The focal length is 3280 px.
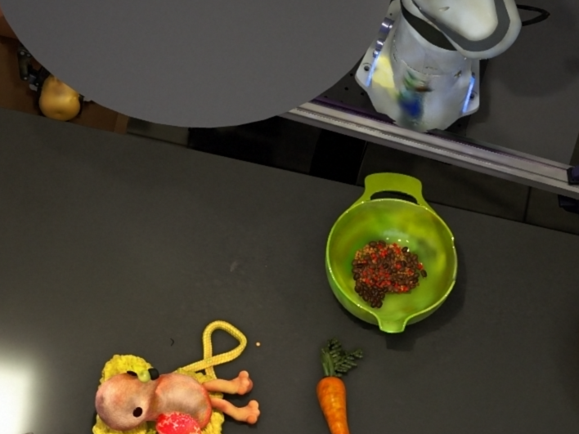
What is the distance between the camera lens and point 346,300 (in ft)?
14.791

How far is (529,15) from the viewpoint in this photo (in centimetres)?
503.3

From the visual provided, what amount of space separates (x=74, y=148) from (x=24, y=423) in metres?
0.433

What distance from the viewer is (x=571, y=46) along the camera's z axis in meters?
5.017

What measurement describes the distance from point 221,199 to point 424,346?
14.08 inches

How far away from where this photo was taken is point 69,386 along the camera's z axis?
14.720 ft

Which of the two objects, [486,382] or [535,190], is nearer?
[486,382]

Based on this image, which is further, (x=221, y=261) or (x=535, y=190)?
(x=535, y=190)

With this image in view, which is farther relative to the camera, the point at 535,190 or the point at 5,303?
the point at 535,190

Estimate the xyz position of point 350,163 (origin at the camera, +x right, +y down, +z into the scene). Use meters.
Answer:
(0.099, -0.086, 5.327)

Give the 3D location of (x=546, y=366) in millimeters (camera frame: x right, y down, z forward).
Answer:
(360, 210, 4591)

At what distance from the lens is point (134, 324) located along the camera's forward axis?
4.541 m

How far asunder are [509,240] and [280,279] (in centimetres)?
33.9

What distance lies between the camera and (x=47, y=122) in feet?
15.316

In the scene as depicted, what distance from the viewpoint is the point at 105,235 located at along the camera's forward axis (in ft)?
15.085

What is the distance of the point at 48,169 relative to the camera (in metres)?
4.634

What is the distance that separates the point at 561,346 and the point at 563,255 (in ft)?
0.470

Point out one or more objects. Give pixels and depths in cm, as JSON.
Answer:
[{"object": "beans", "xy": [406, 265], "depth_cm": 462.0}, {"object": "green bowl", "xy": [397, 218], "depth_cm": 461.6}, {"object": "orange carrot", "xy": [336, 420], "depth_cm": 445.7}]
